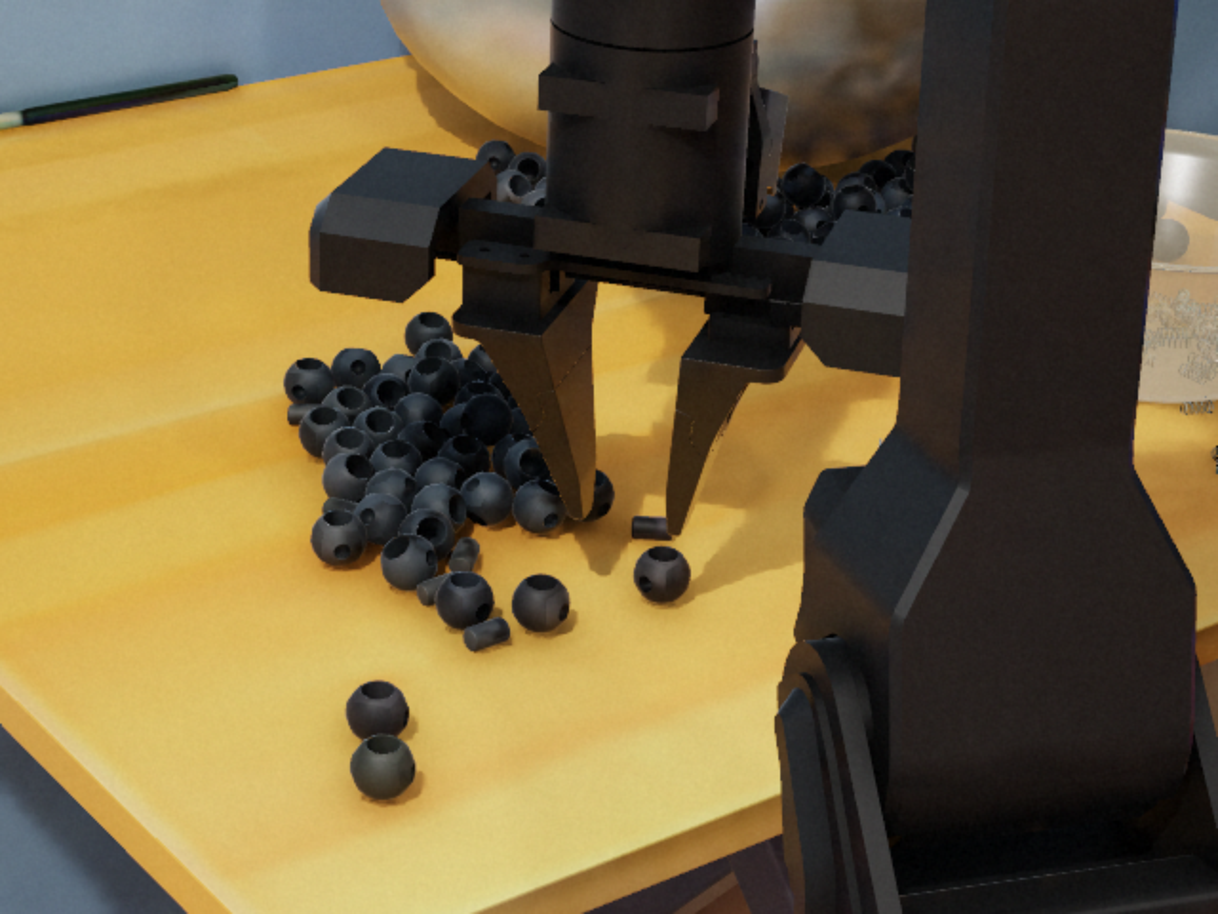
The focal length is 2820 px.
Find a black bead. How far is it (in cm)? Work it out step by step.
Location: (663, 577)
Edges: (662, 546), (662, 603)
Size in the image = 603 - 546 = 57 px
Real size: about 1.9 cm
Distance from the camera = focal length * real size / size in the image = 2820 * 1.9 / 57 = 94.0 cm
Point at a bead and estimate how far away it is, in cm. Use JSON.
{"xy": [804, 185], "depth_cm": 113.6}
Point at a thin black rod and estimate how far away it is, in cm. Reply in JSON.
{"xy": [42, 111], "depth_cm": 122.8}
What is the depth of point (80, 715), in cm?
80.3
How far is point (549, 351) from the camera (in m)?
0.810
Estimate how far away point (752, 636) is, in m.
0.862
